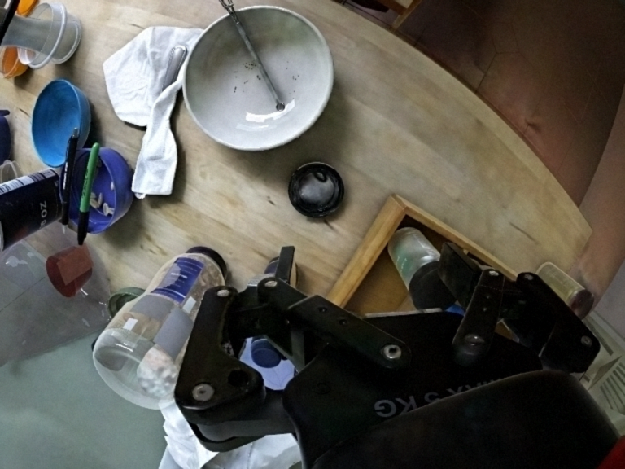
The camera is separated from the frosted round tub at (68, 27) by 0.195 m.
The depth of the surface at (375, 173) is 0.307 m.
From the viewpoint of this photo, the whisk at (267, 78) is 0.244 m away.
